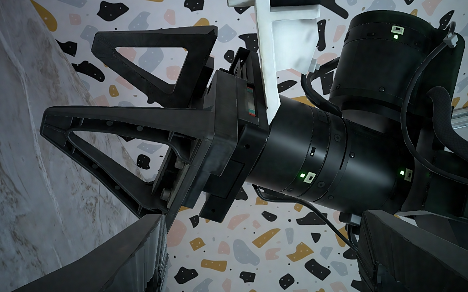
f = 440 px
L/R offset from the gripper to pixel <185, 93>: 4.1 centimeters left
pixel <183, 111> offset from gripper (L/R): 3.0 centimeters left
Euclidean distance to pixel <347, 37> from fingertips: 22.3 centimeters
remaining stroke from the fingertips to pixel <185, 93>: 20.6 centimeters
gripper advance to level with pixel <183, 111>: 10.3 centimeters
